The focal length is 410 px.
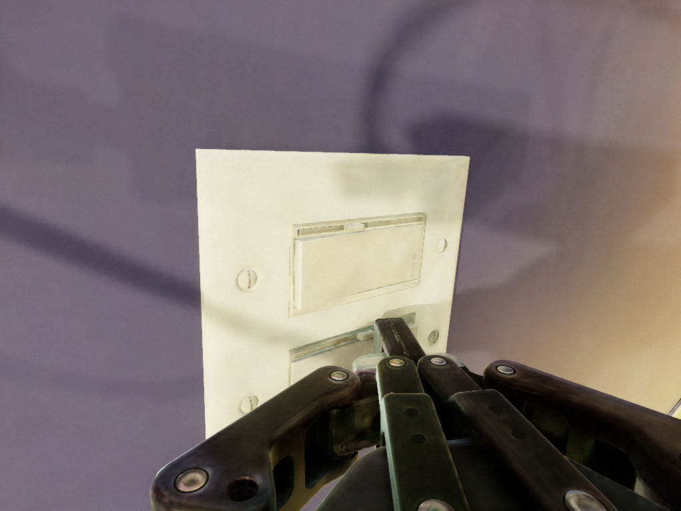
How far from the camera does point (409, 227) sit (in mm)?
171

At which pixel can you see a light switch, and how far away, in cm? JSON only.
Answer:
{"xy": [315, 279], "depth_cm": 14.4}

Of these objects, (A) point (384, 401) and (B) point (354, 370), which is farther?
(B) point (354, 370)

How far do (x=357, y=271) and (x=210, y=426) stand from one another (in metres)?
0.07

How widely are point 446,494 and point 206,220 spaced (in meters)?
0.09

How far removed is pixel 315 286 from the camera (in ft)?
0.48

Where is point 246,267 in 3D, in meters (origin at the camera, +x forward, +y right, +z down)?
(0.131, -0.030, 0.004)

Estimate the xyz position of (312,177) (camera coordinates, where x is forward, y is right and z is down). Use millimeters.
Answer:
(138, -9, -26)

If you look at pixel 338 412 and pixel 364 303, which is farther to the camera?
pixel 364 303

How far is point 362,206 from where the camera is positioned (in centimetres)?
15.5

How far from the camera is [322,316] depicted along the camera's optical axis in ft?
0.51

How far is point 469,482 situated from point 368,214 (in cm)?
9.8

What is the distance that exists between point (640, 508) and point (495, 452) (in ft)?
0.08

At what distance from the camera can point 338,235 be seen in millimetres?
148

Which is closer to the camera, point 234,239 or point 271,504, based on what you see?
point 271,504

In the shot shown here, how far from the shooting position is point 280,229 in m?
0.14

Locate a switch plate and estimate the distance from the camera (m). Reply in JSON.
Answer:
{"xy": [243, 325], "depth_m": 0.135}

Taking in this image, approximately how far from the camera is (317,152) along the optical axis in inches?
5.47

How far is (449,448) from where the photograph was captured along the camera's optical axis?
9.1cm
